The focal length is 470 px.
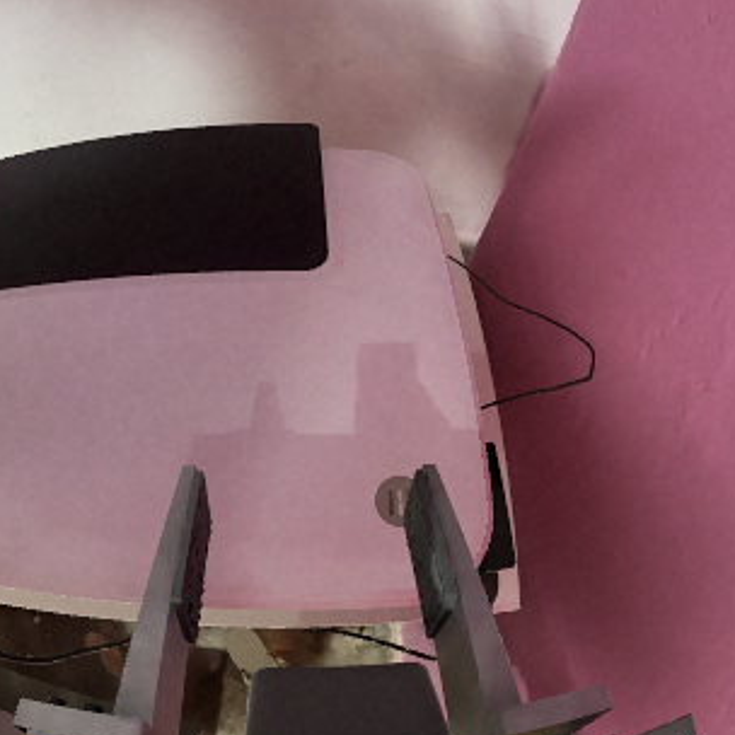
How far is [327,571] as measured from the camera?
178 mm

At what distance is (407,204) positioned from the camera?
0.29m

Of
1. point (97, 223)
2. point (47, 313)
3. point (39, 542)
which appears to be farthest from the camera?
point (97, 223)

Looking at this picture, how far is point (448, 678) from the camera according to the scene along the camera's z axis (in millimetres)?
97

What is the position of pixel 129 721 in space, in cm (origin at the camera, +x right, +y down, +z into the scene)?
(-3.9, 6.2, 5.7)

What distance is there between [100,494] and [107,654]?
96.2 cm

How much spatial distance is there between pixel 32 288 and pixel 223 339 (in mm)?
126

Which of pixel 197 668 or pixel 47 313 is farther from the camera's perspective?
pixel 197 668

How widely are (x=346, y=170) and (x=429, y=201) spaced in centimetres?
5.7

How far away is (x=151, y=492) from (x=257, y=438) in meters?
0.05

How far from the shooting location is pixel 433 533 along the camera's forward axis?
0.377 feet

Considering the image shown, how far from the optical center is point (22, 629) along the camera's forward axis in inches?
30.04

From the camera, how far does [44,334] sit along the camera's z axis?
0.679 ft

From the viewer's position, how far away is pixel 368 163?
0.30 meters

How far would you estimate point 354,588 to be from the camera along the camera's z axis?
176 millimetres

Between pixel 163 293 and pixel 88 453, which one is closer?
pixel 88 453

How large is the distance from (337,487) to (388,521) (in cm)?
2.6

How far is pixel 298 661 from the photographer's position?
87.0cm

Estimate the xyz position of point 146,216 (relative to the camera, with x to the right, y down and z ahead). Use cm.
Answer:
(-12.8, -9.4, 25.0)

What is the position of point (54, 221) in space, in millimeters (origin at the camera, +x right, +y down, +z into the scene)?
(-193, -100, 241)

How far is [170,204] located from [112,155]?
77 mm

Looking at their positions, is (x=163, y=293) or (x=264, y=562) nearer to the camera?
(x=264, y=562)

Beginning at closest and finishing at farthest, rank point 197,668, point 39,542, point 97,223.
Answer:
1. point 39,542
2. point 97,223
3. point 197,668
